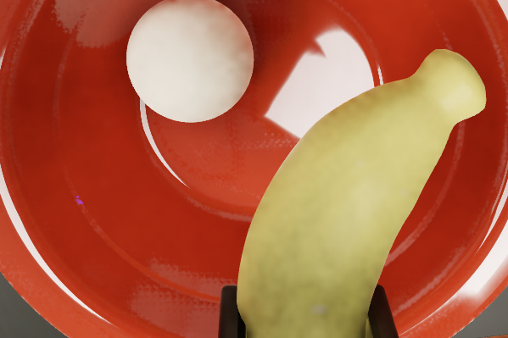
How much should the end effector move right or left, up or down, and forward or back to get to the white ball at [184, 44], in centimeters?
Left: 3 centimetres / up: 6 centimetres / forward: 4 centimetres

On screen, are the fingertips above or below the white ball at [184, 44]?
Below

